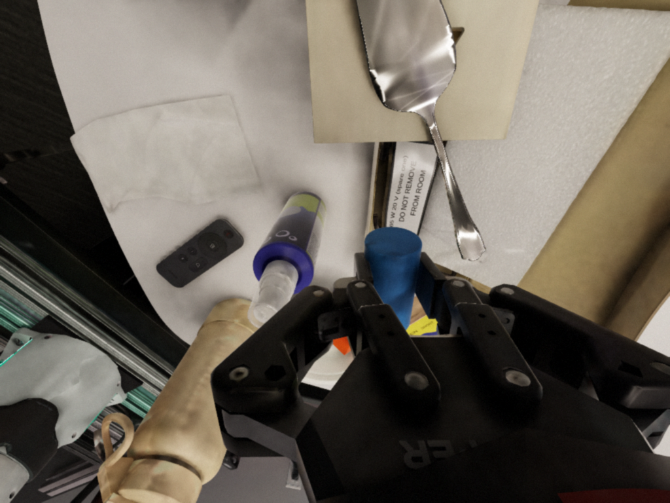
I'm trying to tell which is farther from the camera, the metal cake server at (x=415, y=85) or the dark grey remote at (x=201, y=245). The dark grey remote
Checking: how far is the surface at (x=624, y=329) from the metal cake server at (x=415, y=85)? 9.8 inches
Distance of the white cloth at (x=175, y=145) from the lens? 13.0 inches
